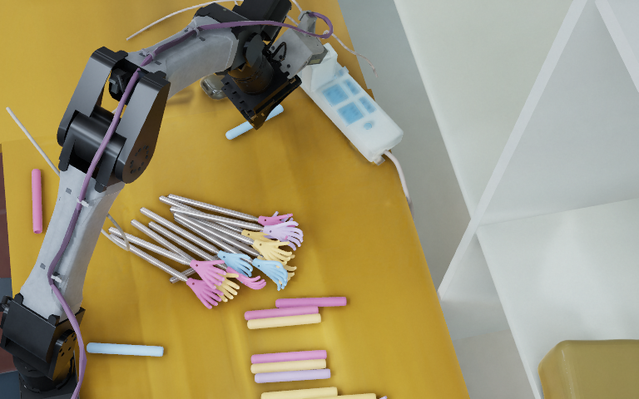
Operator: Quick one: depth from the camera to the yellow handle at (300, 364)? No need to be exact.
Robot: 1.3 m.
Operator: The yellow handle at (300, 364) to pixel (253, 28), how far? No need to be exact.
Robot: 0.5 m.
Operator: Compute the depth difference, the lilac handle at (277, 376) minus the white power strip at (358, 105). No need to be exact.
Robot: -0.2 m.
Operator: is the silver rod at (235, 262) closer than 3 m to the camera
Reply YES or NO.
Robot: YES.
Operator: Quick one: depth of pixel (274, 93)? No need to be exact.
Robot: 1.3 m.
